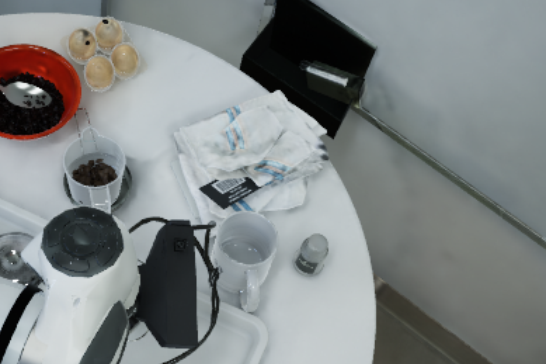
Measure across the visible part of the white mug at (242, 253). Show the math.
Actual size ≈ 12.1 cm
Opposite edges: (229, 292), (257, 212)
Apparent size = sqrt((257 - 229)^2 + (292 - 212)^2) = 85 px
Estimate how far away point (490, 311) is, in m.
1.768
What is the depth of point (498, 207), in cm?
150.2
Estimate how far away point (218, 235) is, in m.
1.115
